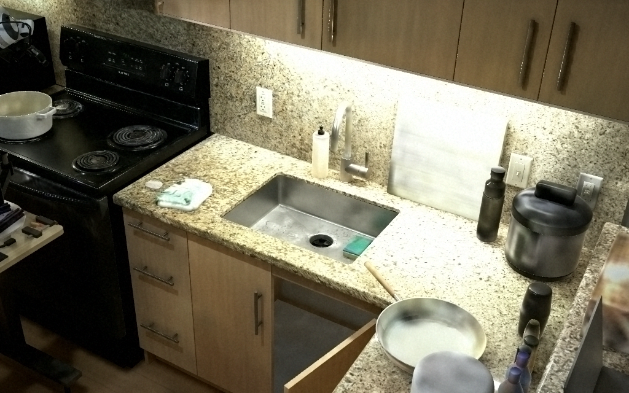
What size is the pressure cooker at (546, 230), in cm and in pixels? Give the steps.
True span ≈ 30.7 cm
Edge pixels: (533, 279), (559, 183)
Span in the image = √((559 − 533)² + (279 − 183)²) = 99 px
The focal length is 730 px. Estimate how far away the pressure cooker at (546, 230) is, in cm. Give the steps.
Distance from the camera = focal length × true span / span in the image = 730 × 30.7 / 99 = 226.4 cm
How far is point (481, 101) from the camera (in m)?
2.383
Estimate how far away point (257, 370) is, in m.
2.680
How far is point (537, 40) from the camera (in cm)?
189.3
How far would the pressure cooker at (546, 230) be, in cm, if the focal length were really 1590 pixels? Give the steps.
Distance from the camera = focal length × true span / span in the image = 1590 × 30.7 / 99 = 493.1 cm
